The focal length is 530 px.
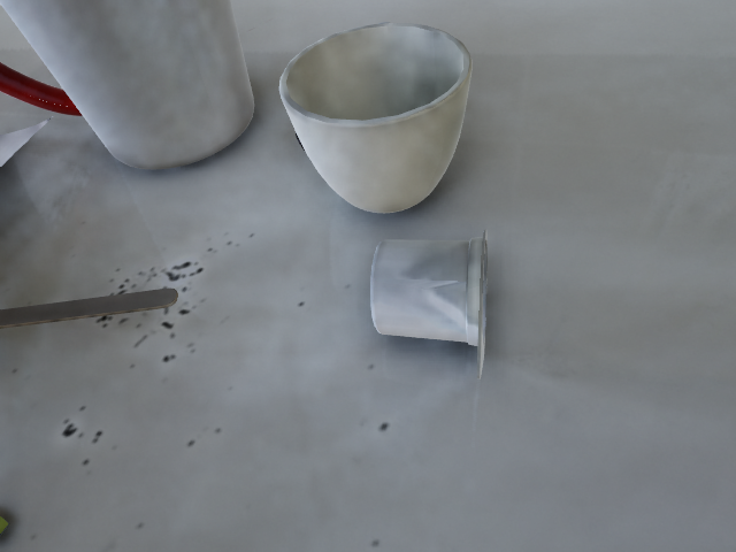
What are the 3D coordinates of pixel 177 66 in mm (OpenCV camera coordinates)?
(-72, -80, 203)

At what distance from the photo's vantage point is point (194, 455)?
14.9cm

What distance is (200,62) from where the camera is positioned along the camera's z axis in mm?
208

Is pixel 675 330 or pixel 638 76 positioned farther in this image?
pixel 638 76

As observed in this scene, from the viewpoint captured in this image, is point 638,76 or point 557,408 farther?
point 638,76

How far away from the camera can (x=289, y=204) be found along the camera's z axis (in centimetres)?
21.2

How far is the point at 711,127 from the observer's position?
210 millimetres

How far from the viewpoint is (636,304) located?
16.2 cm

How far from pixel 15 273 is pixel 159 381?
0.089 metres

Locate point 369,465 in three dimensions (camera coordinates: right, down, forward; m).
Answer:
(0.000, 0.050, 0.141)

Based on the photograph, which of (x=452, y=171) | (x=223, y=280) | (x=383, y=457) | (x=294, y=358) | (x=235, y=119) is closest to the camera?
(x=383, y=457)

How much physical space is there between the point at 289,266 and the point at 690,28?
0.747 ft

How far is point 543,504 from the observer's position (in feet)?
0.425

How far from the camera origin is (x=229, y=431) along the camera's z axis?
0.152 m

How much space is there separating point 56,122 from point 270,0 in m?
0.153

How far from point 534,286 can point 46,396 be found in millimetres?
159

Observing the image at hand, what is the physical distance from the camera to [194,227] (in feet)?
0.691
